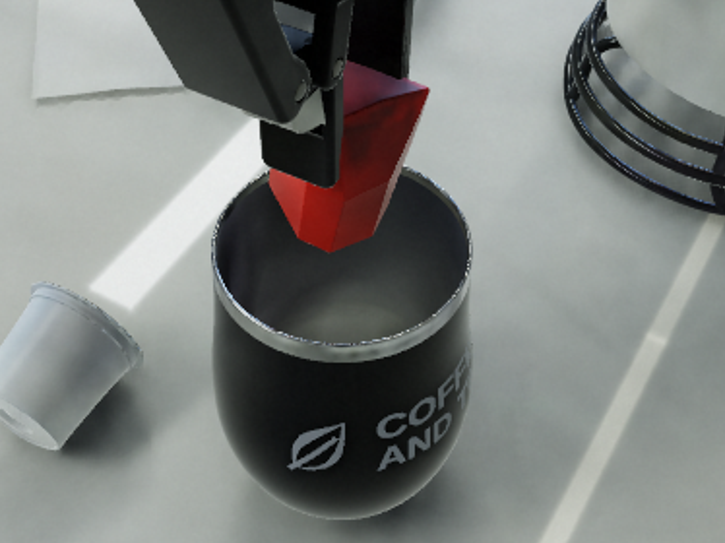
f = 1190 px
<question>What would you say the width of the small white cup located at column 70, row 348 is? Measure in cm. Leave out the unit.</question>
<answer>5.6</answer>
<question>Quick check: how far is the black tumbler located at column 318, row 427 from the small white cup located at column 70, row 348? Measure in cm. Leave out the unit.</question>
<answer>11.3</answer>
